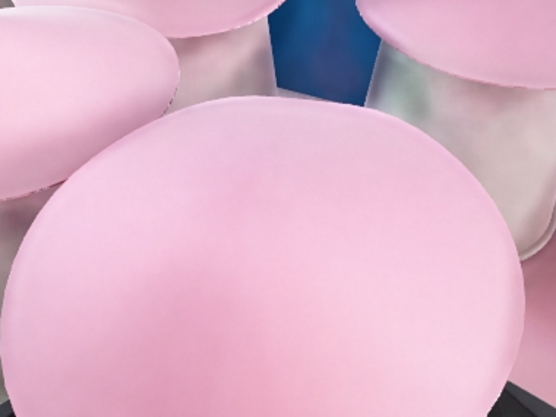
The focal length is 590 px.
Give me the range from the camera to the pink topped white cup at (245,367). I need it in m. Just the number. 0.070
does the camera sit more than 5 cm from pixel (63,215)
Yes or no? Yes
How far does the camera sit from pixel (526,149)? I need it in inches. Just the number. 6.0
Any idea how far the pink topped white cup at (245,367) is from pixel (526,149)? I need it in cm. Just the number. 11.3
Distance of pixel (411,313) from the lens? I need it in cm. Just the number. 7.6
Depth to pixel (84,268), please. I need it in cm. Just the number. 8.2
